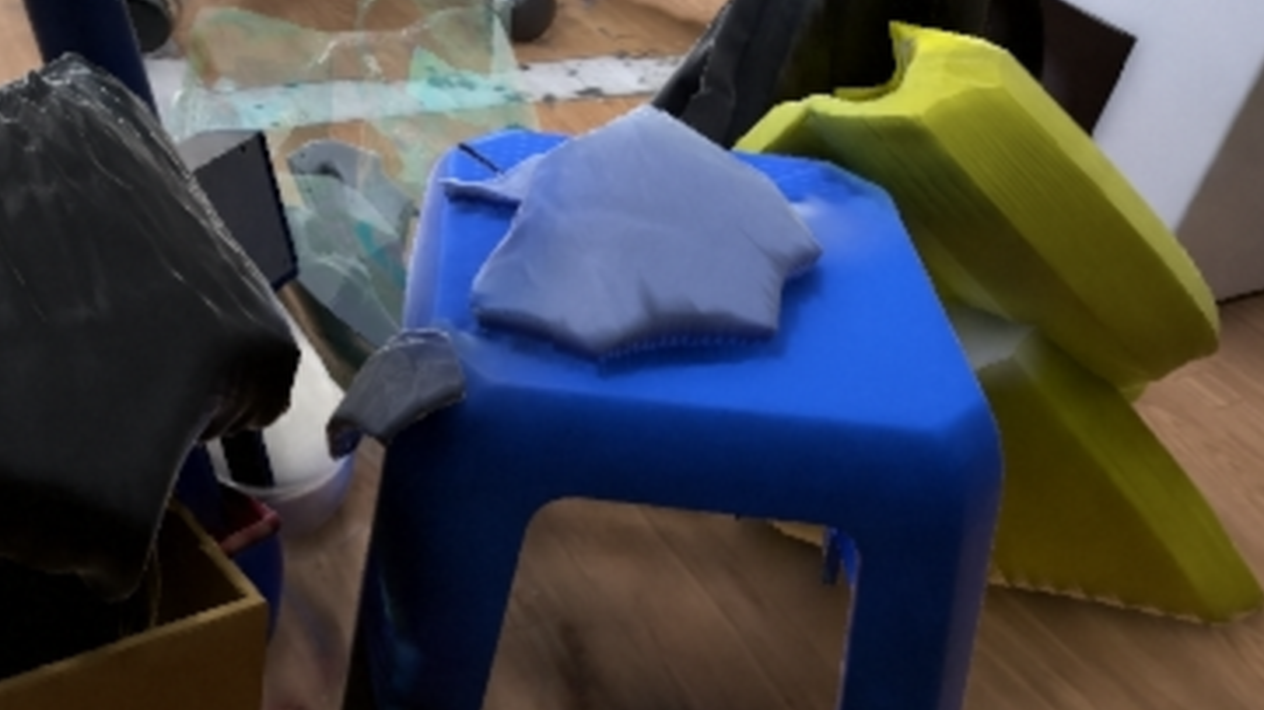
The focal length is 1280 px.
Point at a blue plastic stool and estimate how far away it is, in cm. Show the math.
Position in the image: (470, 400)
Endpoints: (374, 504), (993, 536)
Size in pixels = √((993 - 374)² + (536 - 504)²) = 620 px
Real size ≈ 23.6 cm
Depth = focal length · real size / size in pixels = 1280 · 23.6 / 620 = 48.7 cm
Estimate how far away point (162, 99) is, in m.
1.178
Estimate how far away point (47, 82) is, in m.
0.396
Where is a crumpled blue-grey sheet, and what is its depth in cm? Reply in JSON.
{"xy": [621, 215], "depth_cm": 49.9}
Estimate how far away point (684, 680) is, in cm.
70.4
